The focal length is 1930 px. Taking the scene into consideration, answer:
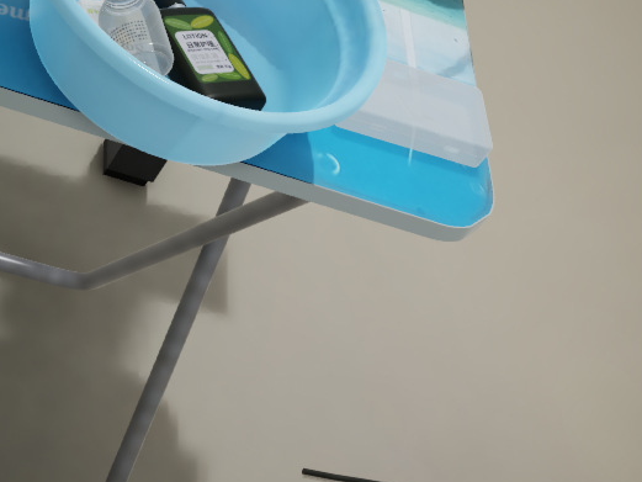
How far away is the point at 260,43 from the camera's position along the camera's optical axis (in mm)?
1370

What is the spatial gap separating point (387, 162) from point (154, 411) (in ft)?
1.353

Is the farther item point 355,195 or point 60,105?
point 355,195

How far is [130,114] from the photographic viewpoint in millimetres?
1212

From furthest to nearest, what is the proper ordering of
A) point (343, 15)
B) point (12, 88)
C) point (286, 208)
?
point (286, 208) > point (343, 15) > point (12, 88)

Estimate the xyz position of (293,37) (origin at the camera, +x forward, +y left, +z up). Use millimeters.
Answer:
(1354, 19, 143)

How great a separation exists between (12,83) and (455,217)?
335 mm

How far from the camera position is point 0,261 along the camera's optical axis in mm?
1843

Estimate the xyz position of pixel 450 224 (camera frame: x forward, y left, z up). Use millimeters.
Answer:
(1370, -92, 11)

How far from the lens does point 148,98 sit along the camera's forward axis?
1194mm

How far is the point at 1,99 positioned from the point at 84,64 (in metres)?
0.073

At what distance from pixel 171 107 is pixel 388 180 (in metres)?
0.225

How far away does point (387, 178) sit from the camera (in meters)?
1.368

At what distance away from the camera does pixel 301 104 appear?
1317 millimetres

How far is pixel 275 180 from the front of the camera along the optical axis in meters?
1.319

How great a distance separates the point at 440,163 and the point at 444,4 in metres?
0.184

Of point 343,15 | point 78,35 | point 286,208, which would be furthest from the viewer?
point 286,208

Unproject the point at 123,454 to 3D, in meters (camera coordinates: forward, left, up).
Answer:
(1.690, 0.173, -0.187)

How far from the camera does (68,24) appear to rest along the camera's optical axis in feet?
3.820

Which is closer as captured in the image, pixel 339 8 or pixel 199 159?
pixel 199 159

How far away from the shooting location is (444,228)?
1368mm

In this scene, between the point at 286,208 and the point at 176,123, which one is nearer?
the point at 176,123

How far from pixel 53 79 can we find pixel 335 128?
0.228 metres
